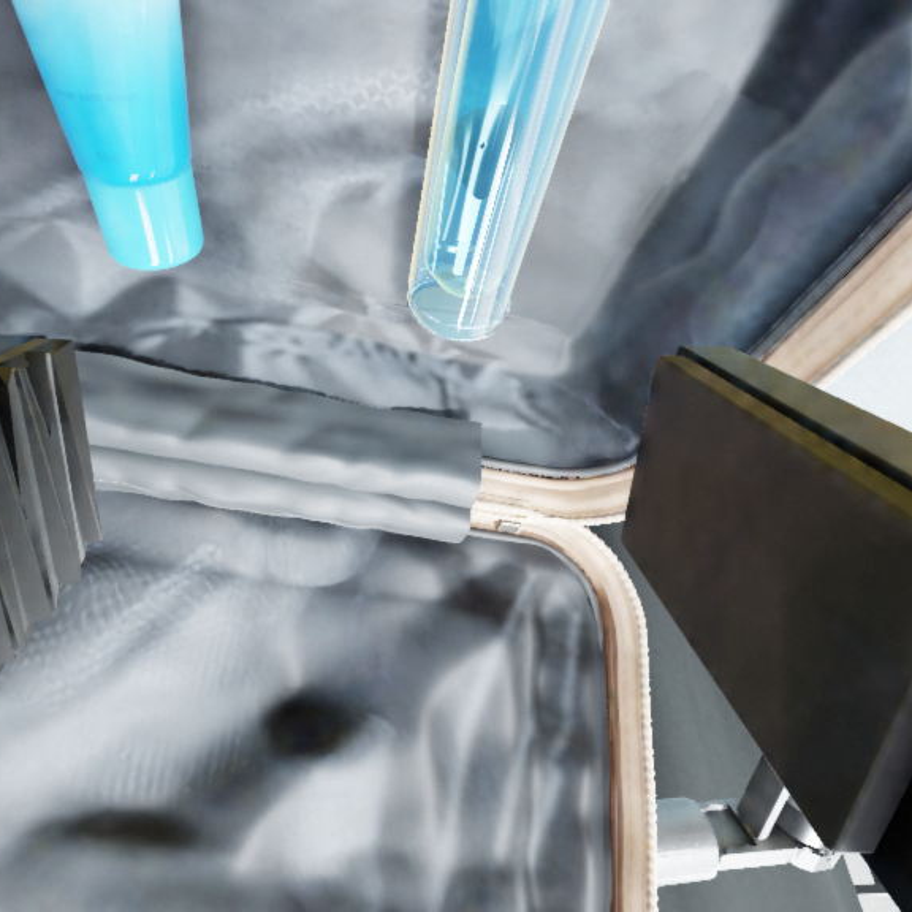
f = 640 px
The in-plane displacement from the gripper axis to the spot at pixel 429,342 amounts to 0.9 inches right and 1.1 inches down.
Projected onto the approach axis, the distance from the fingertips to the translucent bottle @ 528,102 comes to 3.7 inches.
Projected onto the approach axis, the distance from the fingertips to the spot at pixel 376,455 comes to 4.9 inches.
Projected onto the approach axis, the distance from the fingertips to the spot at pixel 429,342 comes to 6.4 inches.
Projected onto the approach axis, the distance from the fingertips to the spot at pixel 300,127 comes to 5.5 inches.
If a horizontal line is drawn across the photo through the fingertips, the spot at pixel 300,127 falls above it.
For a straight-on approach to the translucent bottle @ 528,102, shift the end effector 1.5 inches right and 1.9 inches up.
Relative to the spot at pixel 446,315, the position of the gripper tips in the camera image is lower.
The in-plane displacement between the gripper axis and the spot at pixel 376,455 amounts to 0.1 inches right and 2.2 inches down.
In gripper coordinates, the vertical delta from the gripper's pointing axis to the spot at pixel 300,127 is 1.8 inches up.
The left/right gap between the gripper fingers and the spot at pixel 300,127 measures 0.8 inches left.
